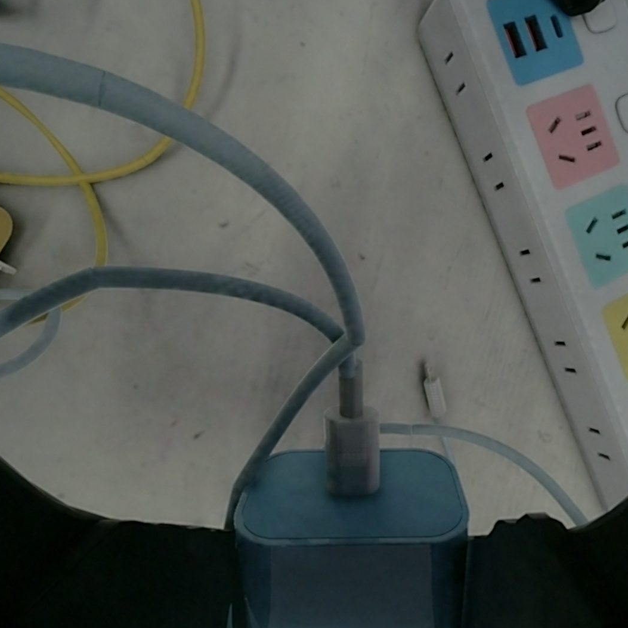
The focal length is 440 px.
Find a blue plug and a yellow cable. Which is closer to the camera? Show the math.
Blue plug: pixel (314, 550), depth ≈ 7.3 cm
Yellow cable: pixel (2, 92), depth ≈ 15.1 cm
Compare the depths: 7.3 < 15.1
Closer: blue plug
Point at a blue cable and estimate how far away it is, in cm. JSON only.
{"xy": [163, 118], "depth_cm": 3.8}
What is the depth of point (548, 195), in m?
0.171
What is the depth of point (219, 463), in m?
0.170
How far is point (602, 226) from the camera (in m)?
0.178
